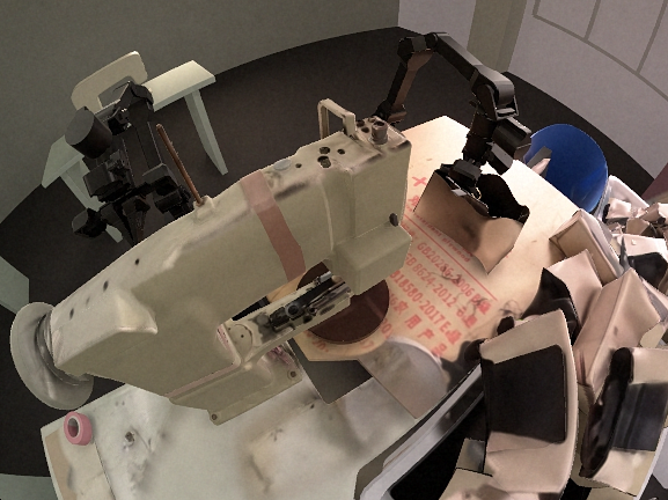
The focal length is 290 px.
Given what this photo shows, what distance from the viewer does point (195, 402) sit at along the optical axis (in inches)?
15.54

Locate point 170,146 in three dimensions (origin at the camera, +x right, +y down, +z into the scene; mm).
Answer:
(-126, -79, 192)

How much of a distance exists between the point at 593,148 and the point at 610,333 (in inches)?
50.62

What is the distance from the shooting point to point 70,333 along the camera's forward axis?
0.606 feet

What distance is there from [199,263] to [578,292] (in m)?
0.68

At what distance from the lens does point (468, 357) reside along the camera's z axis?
0.50 meters

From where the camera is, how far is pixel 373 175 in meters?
0.27

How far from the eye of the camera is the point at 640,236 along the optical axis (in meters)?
0.58

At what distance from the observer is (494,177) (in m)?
0.60

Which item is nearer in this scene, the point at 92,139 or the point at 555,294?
the point at 92,139

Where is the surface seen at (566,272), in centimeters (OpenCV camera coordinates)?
(49.6, 4.9, 48.6)

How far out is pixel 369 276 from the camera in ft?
1.11

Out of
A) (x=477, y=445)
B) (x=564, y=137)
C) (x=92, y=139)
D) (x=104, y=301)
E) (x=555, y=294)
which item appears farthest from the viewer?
(x=564, y=137)

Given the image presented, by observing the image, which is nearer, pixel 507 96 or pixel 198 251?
pixel 198 251

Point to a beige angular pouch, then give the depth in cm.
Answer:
(606, 322), 37.5 cm

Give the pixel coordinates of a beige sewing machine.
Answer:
[325, 198]

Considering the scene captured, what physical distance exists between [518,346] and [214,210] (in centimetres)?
49.6

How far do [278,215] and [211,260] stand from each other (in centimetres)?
7.2

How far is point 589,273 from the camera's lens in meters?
0.48
